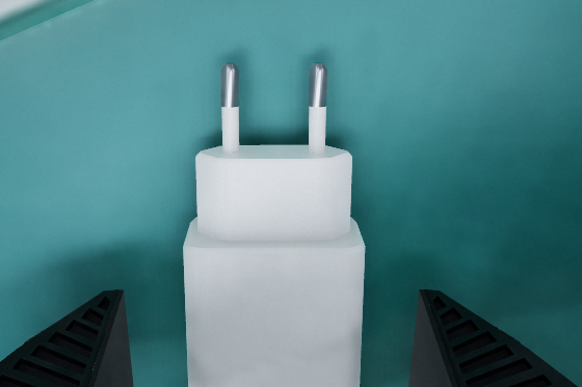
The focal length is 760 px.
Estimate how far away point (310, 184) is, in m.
0.160
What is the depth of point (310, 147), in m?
0.164
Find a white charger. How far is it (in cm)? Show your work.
Pixel: (270, 296)
Edge pixels: (184, 238), (362, 238)
Span in pixels = 362 - 184 = 178 px
Actual span ≈ 3.8 cm
Depth = focal length × actual span / span in pixels = 760 × 3.8 / 178 = 16.2 cm
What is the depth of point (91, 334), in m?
0.153
